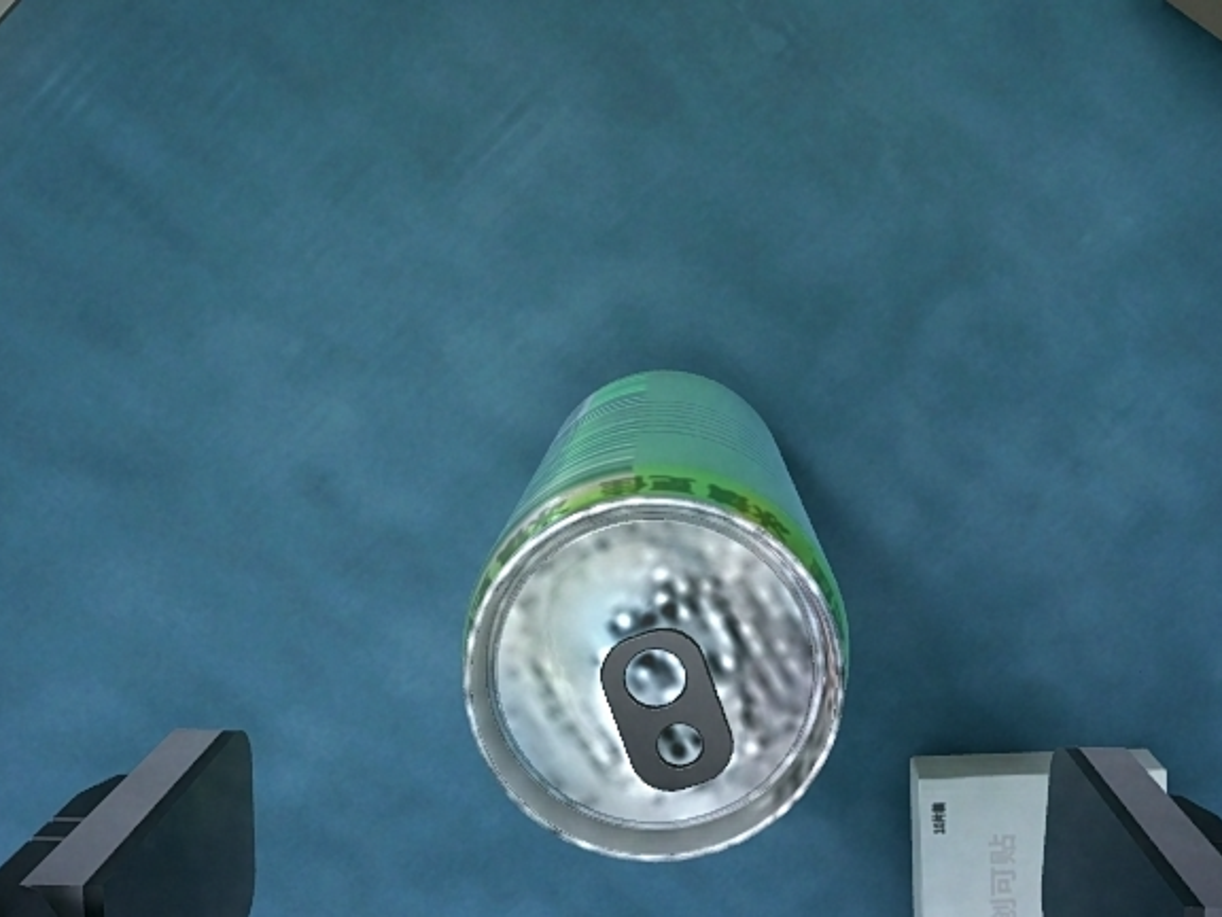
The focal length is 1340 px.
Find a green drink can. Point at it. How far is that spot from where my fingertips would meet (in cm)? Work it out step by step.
Where the fingertips would meet: at (650, 799), depth ~ 15.0 cm
Green drink can: at (705, 648), depth ~ 19.2 cm
Forward = object depth - fingertip depth = 19.2 - 15.0 = 4.2 cm
Right of the fingertips ~ 0.7 cm
Down from the fingertips ~ -1.1 cm
Distance = sqrt(forward**2 + right**2 + down**2) = sqrt(4.2**2 + 0.7**2 + (-1.1)**2) = 4.4 cm
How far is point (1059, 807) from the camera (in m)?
0.139
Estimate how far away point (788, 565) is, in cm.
19.0
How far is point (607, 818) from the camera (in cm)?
19.8
